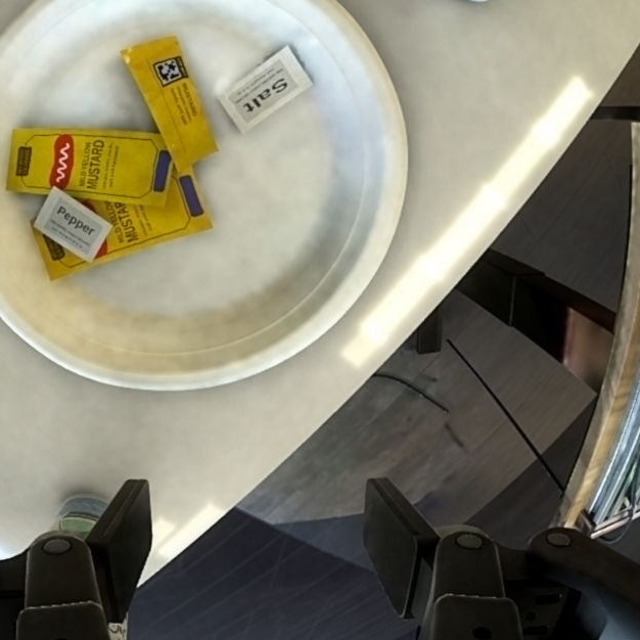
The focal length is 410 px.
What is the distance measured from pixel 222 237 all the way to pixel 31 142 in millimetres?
112

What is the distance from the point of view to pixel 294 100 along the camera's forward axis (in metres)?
0.183

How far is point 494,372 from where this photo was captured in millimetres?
1360

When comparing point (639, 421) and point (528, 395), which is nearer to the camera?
point (639, 421)

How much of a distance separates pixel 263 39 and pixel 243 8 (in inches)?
0.73

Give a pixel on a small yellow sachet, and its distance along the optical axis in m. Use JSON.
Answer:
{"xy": [173, 95], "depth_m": 0.165}

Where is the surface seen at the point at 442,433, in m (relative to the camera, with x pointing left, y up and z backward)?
(-0.451, -0.398, -1.412)

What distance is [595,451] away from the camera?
17.39 inches

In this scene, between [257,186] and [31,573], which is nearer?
[31,573]

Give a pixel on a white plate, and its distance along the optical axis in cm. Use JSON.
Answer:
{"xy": [271, 299], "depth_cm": 21.0}

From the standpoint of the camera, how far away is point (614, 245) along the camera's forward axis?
128.5 cm

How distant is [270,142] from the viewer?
7.39 inches

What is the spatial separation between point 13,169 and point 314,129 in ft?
0.503

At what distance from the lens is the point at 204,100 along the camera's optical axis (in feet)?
0.571

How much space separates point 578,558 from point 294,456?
4.405 ft

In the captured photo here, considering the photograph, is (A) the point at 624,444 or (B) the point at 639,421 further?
(A) the point at 624,444

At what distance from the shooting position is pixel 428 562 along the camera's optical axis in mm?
68

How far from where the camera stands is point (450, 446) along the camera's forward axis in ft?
4.737

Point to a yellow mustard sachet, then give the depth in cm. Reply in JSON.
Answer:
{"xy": [132, 178], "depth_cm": 17.5}

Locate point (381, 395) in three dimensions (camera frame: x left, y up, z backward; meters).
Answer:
(-0.201, -0.236, -1.299)
